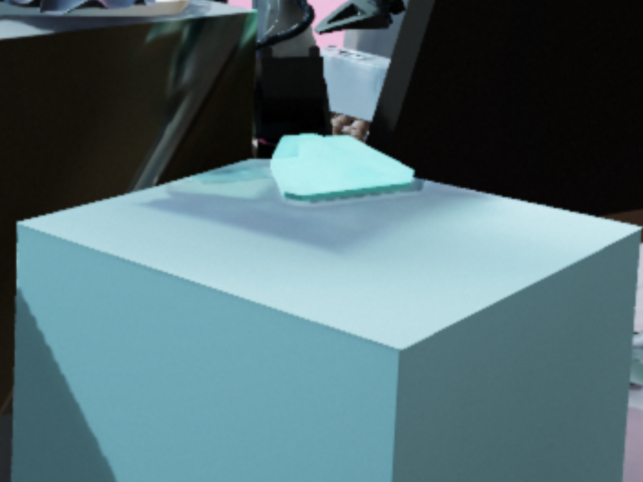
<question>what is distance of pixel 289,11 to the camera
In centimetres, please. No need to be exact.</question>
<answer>281 cm</answer>
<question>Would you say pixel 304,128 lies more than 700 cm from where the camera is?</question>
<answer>no</answer>
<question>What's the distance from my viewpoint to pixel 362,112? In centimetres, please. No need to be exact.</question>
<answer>333 cm</answer>
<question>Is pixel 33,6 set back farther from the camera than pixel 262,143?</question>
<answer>no</answer>
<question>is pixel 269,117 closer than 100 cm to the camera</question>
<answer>no</answer>
